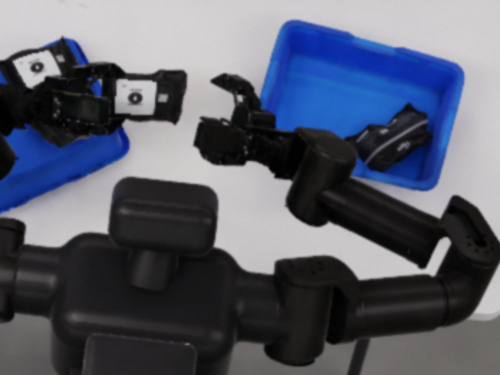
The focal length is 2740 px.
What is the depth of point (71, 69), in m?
4.308
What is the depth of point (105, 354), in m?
3.680
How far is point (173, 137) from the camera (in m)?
4.599
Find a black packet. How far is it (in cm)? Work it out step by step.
Pixel: (151, 88)
Edge pixels: (143, 73), (143, 122)
Apparent size = 122 - 73 = 49 px
True size ≈ 7.9 cm
Distance = focal length * true size / apparent size = 2740 * 7.9 / 49 = 441.8 cm
